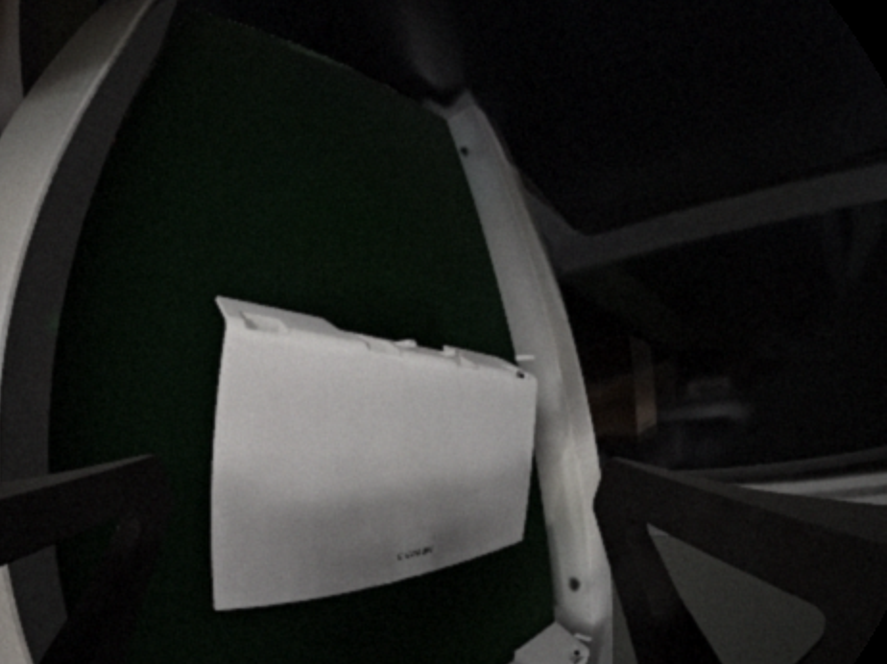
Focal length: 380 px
How far to the left or right of where the gripper is pointing is the white plastic housing at pixel <325, 480>? Roughly is fine. 3 centimeters left
Does the extended centerline of the gripper come within 4 centimeters of the spot at <436, 425>? no
Should you shift left or right to be lined up with the spot at <373, 315>? left
Depth estimate for the white plastic housing at pixel <325, 480>, please. Roughly is fine. 17 centimeters
